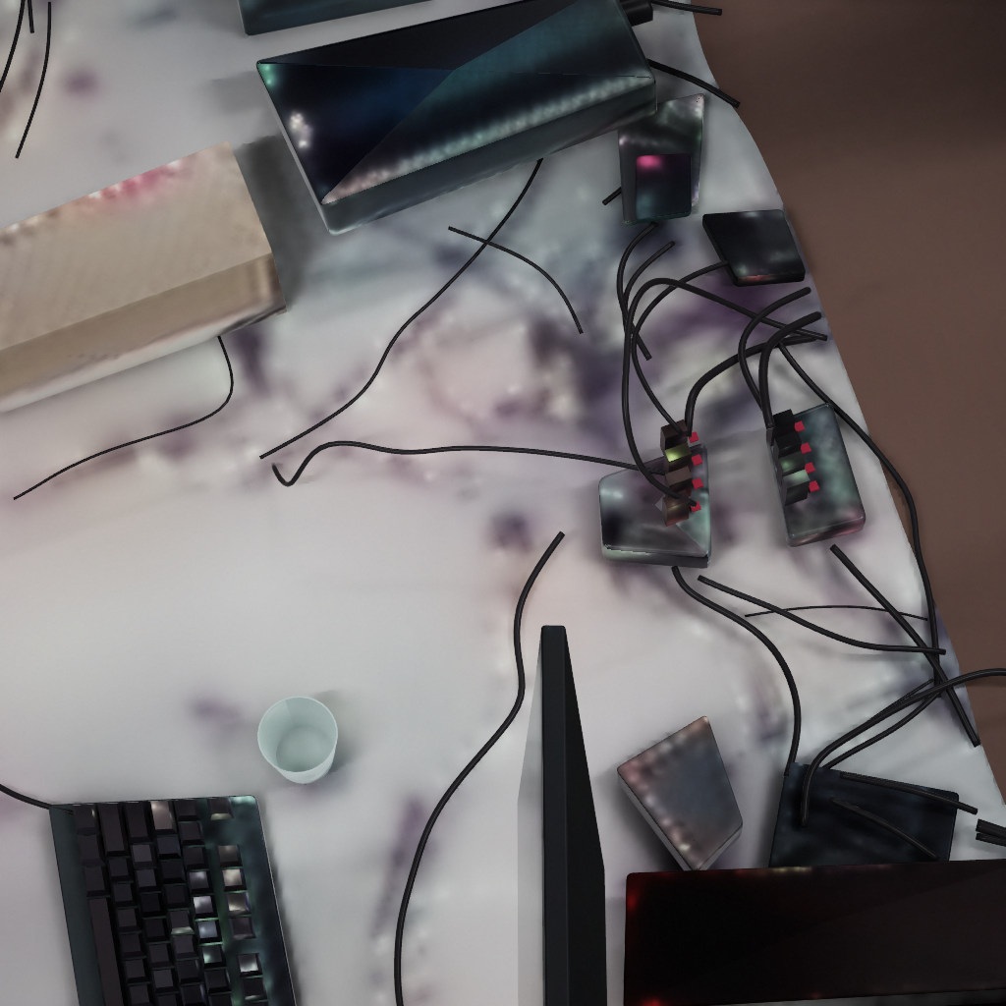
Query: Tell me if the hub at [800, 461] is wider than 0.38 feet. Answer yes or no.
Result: No.
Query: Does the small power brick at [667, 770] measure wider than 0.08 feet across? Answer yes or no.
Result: Yes.
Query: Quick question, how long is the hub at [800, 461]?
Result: 0.3 feet.
